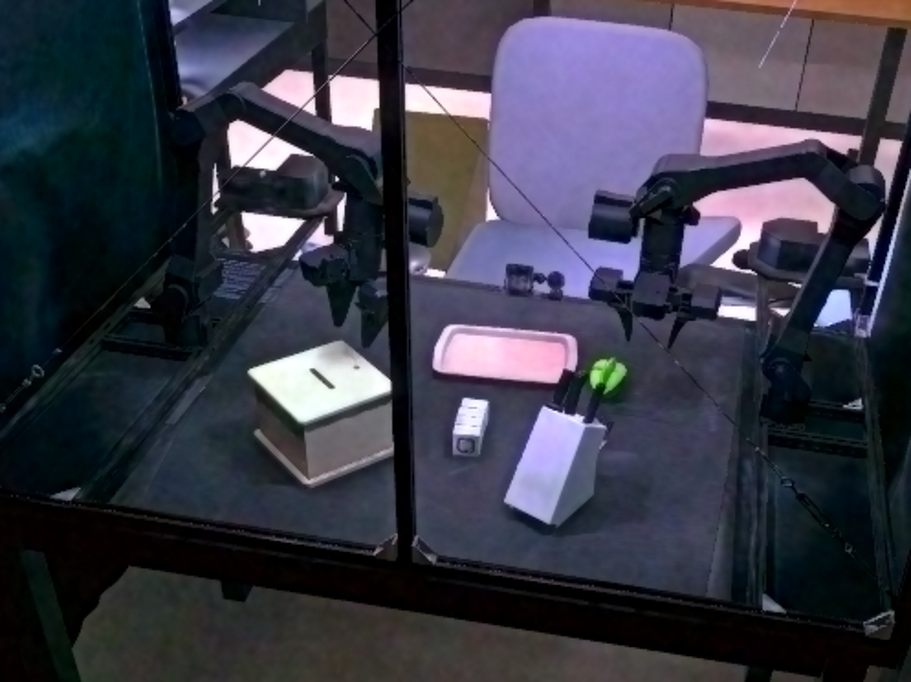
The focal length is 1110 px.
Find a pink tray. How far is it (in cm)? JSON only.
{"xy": [512, 358], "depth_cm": 178.6}
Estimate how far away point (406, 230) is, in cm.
111.3
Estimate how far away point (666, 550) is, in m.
1.441
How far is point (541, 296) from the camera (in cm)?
196.1
